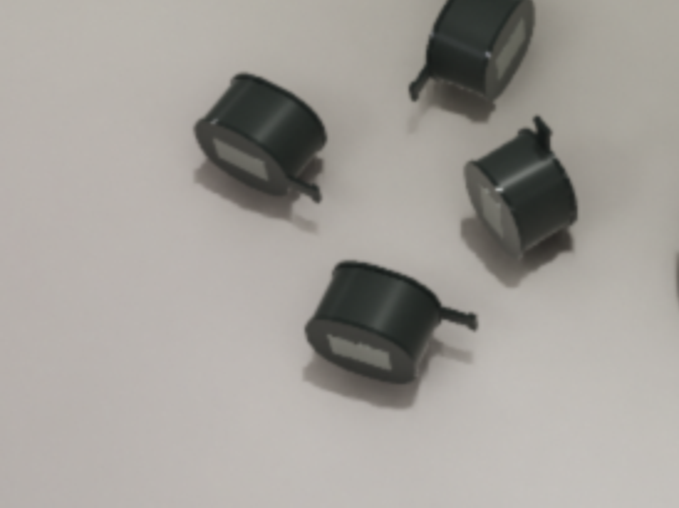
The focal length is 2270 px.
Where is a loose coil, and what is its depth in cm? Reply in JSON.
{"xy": [521, 194], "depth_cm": 63.9}
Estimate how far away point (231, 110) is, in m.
0.661
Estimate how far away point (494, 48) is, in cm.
67.4
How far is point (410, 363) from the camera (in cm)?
62.4
